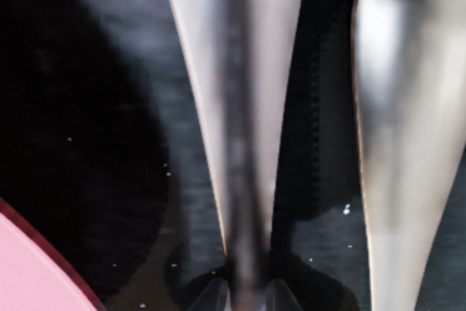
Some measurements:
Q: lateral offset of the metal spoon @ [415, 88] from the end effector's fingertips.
That's 0.9 inches right.

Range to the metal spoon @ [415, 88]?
Depth: 3.5 inches.

